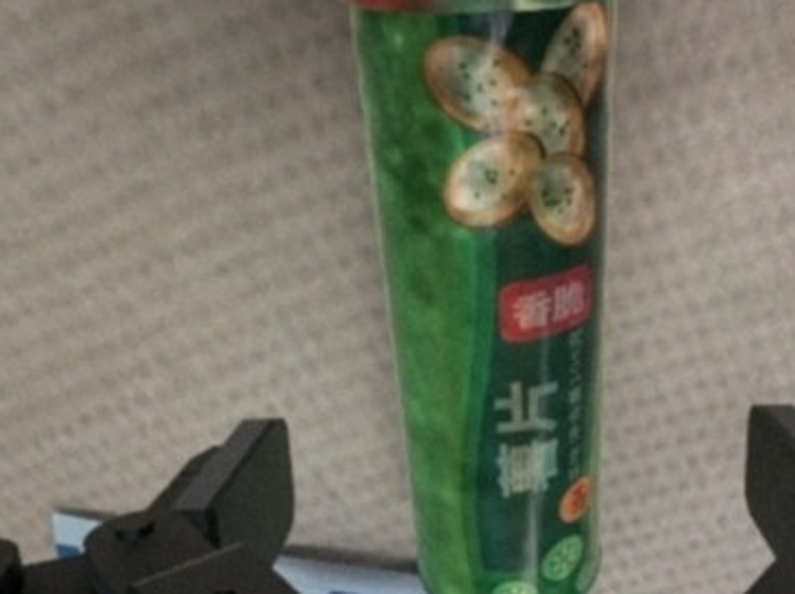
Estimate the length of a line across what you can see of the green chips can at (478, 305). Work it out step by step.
Physical size ~ 6.3 cm
Edges: (387, 308), (607, 301)
Size in the image = sqrt((607 - 387)**2 + (308 - 301)**2) = 220 px
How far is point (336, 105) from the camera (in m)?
0.25
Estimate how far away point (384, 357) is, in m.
0.30
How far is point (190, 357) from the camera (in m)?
0.30
